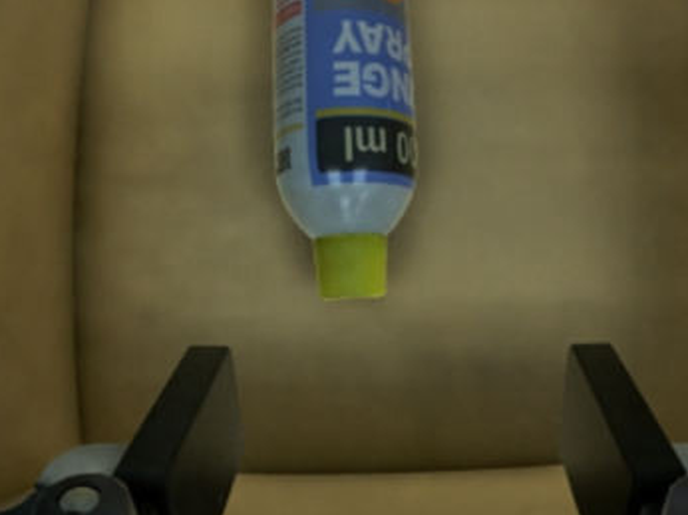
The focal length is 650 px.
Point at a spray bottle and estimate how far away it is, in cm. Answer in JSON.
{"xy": [321, 154], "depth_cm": 26.6}
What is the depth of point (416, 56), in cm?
33.3
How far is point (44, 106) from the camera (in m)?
0.304
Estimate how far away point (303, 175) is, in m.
0.270
